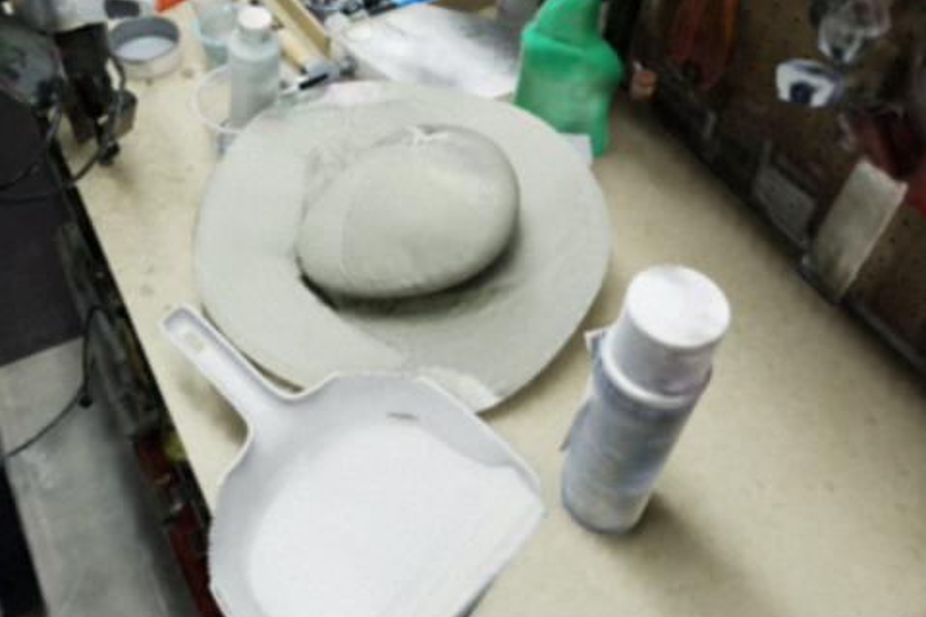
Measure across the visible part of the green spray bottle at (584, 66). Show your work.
Actual size ≈ 10.6 cm
Endpoints: (521, 51), (622, 75)
Size in the image = √((622 − 521)² + (75 − 51)²) = 104 px
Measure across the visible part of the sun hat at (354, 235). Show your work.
Actual size ≈ 38.5 cm
Endpoints: (196, 214), (605, 270)
Size in the image = √((605 − 196)² + (270 − 214)²) = 413 px
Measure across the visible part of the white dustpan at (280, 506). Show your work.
Actual size ≈ 22.0 cm
Endpoints: (210, 583), (401, 375)
Size in the image = √((401 − 210)² + (583 − 375)²) = 282 px
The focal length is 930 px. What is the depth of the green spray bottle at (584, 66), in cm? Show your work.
Depth = focal length × actual size ÷ size in the image = 930 × 10.6 ÷ 104 = 94.8 cm
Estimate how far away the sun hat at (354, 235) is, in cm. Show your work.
Depth = focal length × actual size ÷ size in the image = 930 × 38.5 ÷ 413 = 86.7 cm
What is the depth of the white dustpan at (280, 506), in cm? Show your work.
Depth = focal length × actual size ÷ size in the image = 930 × 22.0 ÷ 282 = 72.6 cm
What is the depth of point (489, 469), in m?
0.77
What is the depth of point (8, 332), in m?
1.96
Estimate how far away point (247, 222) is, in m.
0.88
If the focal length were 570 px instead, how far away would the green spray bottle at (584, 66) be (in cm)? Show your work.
Depth = focal length × actual size ÷ size in the image = 570 × 10.6 ÷ 104 = 58.1 cm
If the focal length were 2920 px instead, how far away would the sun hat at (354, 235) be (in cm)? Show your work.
Depth = focal length × actual size ÷ size in the image = 2920 × 38.5 ÷ 413 = 272.2 cm
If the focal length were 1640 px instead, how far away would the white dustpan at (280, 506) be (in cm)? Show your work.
Depth = focal length × actual size ÷ size in the image = 1640 × 22.0 ÷ 282 = 127.9 cm
